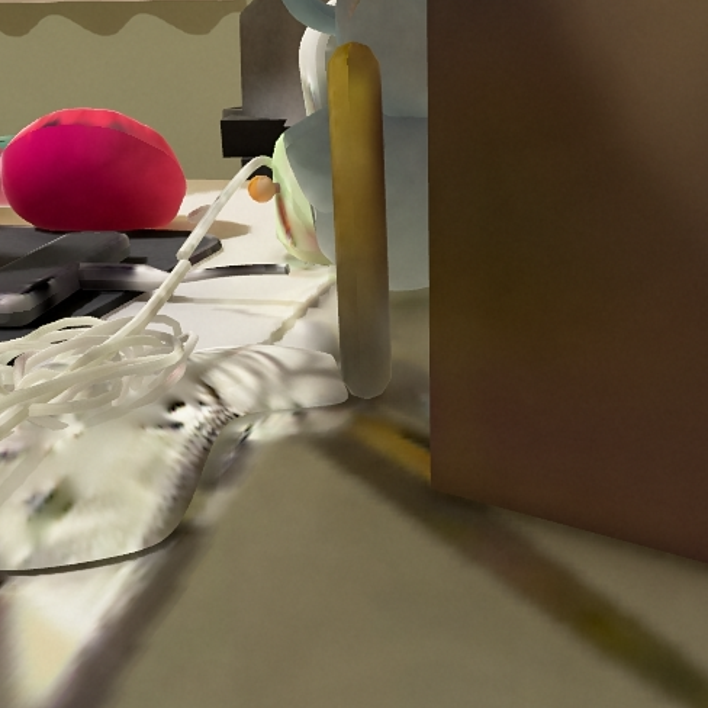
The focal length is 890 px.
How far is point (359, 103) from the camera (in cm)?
19.4
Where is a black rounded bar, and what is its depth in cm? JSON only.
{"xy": [10, 285], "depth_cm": 25.9}
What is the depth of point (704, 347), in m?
0.13
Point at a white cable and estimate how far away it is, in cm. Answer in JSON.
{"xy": [241, 174], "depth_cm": 29.5}
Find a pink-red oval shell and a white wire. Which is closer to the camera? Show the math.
Pink-red oval shell: pixel (108, 160), depth: about 34.9 cm
White wire: pixel (19, 414), depth: about 16.5 cm
Depths: 16.5 < 34.9
Answer: white wire
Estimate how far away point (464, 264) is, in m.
0.15
